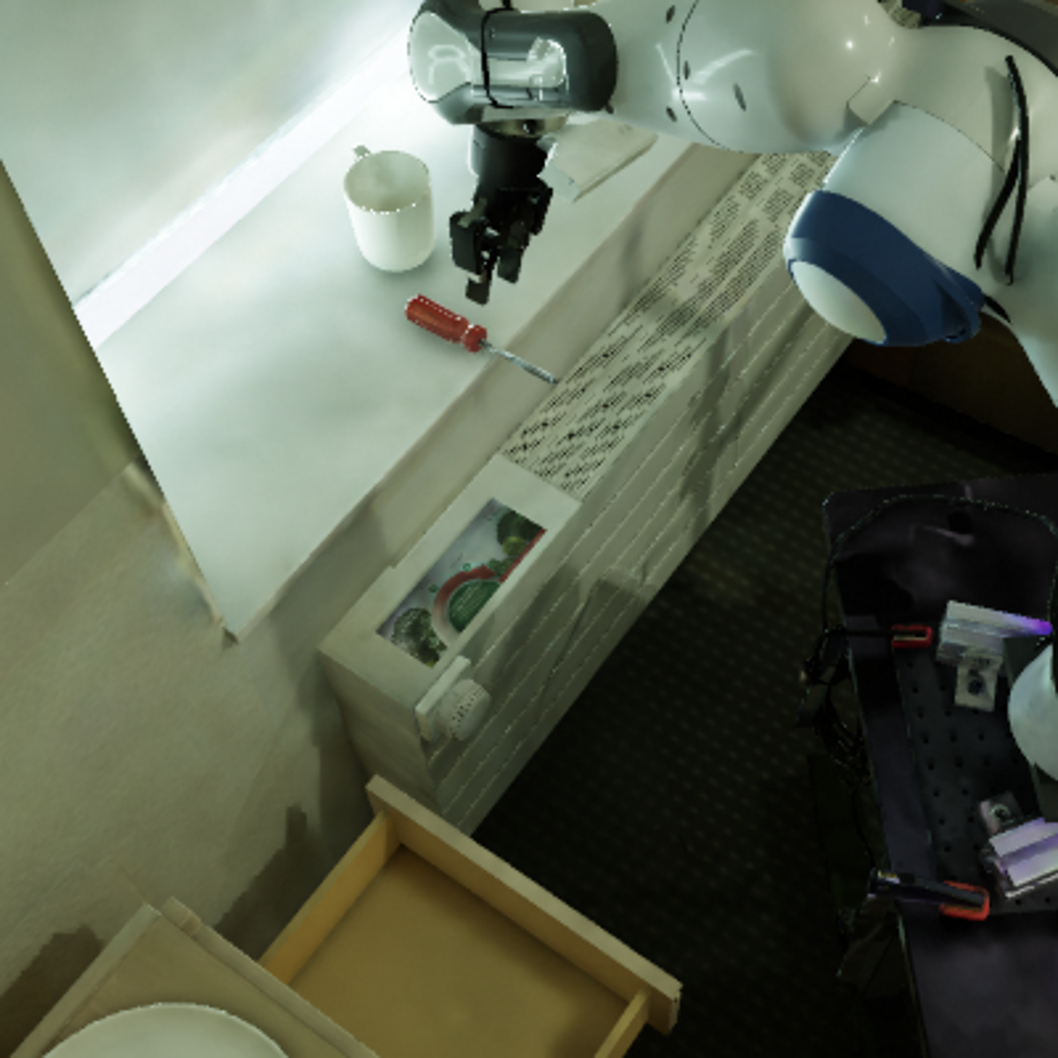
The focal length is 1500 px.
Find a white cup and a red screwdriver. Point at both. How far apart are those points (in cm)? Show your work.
White cup: pixel (384, 178), depth ~ 158.2 cm
Red screwdriver: pixel (432, 318), depth ~ 153.1 cm
Difference in the image plane ~ 16.5 cm
Depth difference = 158.2 - 153.1 = 5.1 cm
Distance = sqrt(difference in the image plane**2 + depth difference**2) = sqrt(16.5**2 + 5.1**2) = 17.3 cm
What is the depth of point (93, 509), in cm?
111.8
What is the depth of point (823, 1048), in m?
1.926
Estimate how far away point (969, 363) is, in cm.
225.8
